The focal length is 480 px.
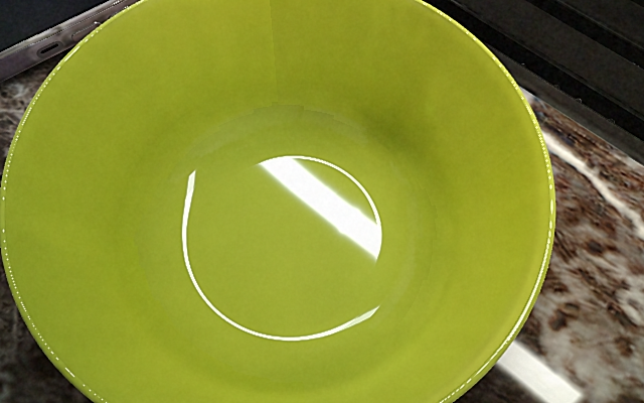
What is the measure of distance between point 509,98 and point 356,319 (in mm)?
69

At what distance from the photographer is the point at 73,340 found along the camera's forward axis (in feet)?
0.296

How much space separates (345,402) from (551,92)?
0.138 metres

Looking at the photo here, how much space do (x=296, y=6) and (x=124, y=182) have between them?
0.067m

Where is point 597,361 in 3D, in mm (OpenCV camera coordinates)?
(78, 45, 138)

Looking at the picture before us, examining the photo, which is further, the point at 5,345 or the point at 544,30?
the point at 544,30

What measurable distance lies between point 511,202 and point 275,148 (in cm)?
7.6

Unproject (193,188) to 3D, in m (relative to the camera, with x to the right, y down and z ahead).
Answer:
(-0.039, -0.004, 0.148)

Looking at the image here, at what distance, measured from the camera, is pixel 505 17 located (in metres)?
0.193

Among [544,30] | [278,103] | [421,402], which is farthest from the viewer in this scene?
[544,30]

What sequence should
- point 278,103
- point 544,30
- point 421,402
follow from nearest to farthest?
point 421,402 < point 278,103 < point 544,30

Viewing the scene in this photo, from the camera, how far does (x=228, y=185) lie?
0.491 feet

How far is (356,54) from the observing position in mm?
139

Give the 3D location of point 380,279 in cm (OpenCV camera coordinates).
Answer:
(1.7, 2.2, 13.8)

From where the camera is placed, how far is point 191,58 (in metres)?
0.134

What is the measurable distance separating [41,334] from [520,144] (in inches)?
4.09

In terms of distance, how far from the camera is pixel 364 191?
150 mm

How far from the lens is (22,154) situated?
101 mm

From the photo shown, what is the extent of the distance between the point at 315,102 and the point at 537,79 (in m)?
0.088

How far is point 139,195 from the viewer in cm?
13.7

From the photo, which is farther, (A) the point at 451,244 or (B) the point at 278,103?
(B) the point at 278,103

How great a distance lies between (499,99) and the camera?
11.5cm

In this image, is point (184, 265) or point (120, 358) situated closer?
point (120, 358)
